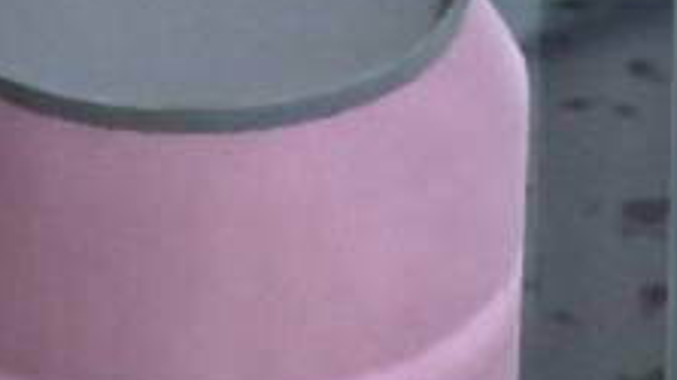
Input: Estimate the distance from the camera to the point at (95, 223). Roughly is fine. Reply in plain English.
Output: I'd say 57 cm.
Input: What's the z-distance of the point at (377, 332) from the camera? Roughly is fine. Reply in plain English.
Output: Close to 58 cm.
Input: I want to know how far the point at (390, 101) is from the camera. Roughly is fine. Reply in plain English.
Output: Around 57 cm.
